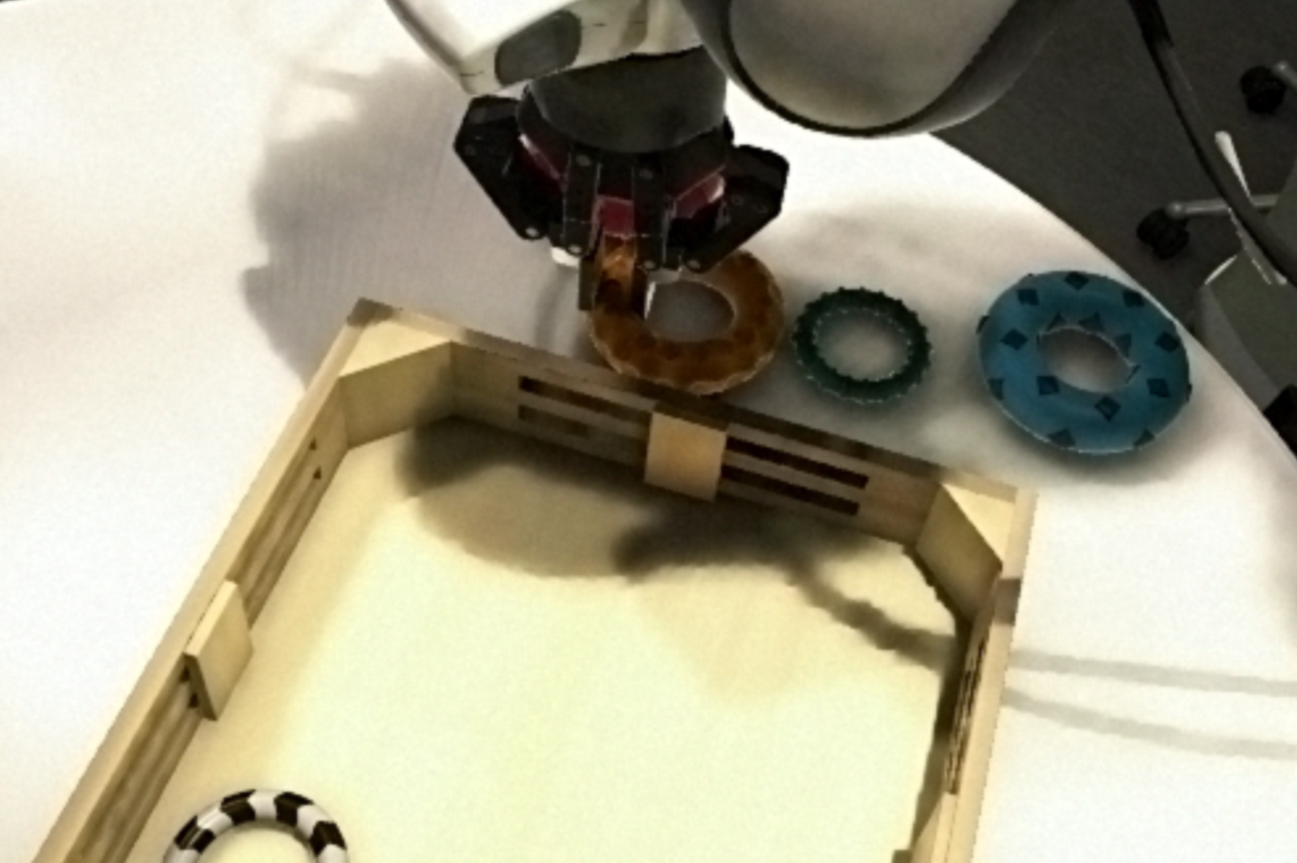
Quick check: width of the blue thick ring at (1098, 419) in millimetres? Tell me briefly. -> Roughly 95mm.
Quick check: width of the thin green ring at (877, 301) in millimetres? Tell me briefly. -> Roughly 61mm.
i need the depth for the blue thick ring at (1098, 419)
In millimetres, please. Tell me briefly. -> That's 689mm.
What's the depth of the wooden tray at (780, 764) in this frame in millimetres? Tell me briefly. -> I'd say 596mm.
